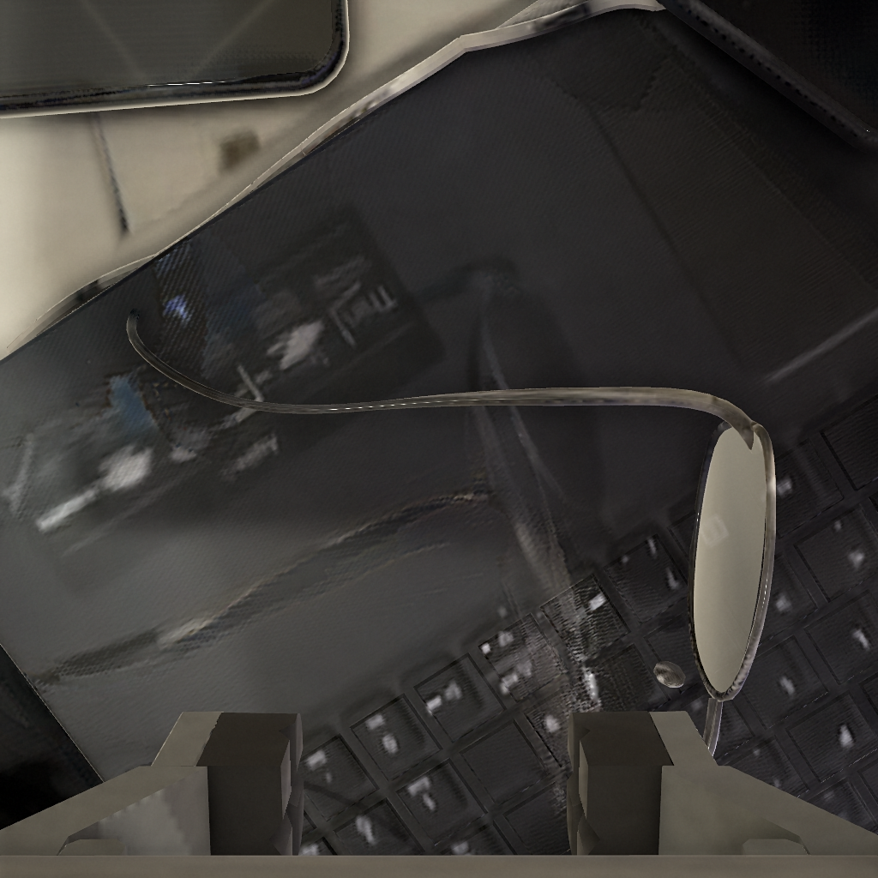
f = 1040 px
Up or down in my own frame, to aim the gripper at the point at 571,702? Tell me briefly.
Go down.
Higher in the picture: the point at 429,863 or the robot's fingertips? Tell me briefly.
The robot's fingertips are higher in the picture.
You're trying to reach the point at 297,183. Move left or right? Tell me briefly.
Pretty sure it's left.
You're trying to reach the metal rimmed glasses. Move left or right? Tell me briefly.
Pretty sure it's right.
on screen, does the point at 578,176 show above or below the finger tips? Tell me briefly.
In the frame, the point at 578,176 is above the finger tips.
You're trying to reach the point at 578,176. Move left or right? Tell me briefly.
Pretty sure it's right.
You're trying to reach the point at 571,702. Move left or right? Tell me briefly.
Pretty sure it's right.
